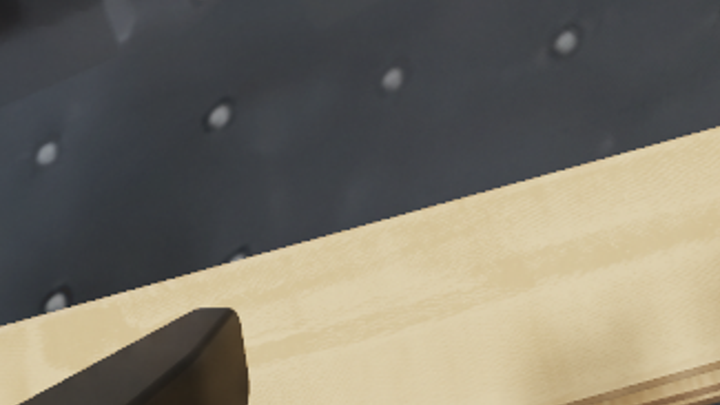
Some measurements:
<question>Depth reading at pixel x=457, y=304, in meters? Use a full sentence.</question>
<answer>Pixel x=457, y=304 lies at roughly 0.422 metres from the camera.</answer>
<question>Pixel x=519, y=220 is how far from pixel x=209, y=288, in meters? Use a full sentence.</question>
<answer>The straight-line distance between pixel x=209, y=288 and pixel x=519, y=220 is 0.122 metres.</answer>
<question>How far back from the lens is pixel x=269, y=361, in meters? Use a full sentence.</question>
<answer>Judging by eye, pixel x=269, y=361 is 0.430 metres from the camera.</answer>
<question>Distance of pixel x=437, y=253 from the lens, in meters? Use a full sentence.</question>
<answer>Pixel x=437, y=253 lies at roughly 0.431 metres from the camera.</answer>
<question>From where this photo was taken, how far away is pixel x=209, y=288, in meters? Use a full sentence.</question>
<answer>The range from the camera to pixel x=209, y=288 is 0.446 metres.</answer>
